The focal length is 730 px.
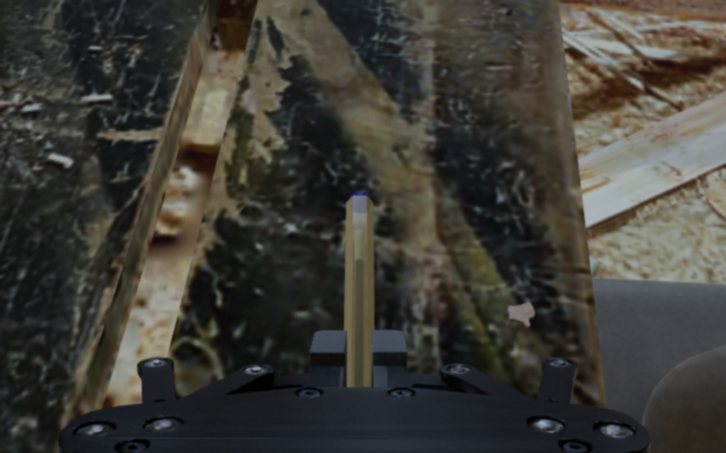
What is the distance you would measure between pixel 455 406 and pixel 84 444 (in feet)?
0.191

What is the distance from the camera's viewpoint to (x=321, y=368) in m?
0.160

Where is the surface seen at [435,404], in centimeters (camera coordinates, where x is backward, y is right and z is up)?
(-12.3, 1.2, -3.0)

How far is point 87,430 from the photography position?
0.112m

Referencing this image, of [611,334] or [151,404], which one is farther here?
[611,334]

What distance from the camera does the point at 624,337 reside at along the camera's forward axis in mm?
841

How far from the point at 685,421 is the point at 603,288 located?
0.850ft

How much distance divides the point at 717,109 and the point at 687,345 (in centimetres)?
68.1

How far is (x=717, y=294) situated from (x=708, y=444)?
305 mm

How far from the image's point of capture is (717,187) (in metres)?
1.290

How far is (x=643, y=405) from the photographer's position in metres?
0.793

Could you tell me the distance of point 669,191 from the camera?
1.256m

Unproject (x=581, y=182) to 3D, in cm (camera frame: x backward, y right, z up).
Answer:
(-125.4, 37.6, 7.6)

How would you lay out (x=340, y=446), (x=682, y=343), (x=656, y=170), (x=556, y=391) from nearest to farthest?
(x=340, y=446)
(x=556, y=391)
(x=682, y=343)
(x=656, y=170)

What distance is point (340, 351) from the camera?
0.162 meters

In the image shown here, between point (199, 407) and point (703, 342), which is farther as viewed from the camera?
point (703, 342)

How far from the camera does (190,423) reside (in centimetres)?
11.5
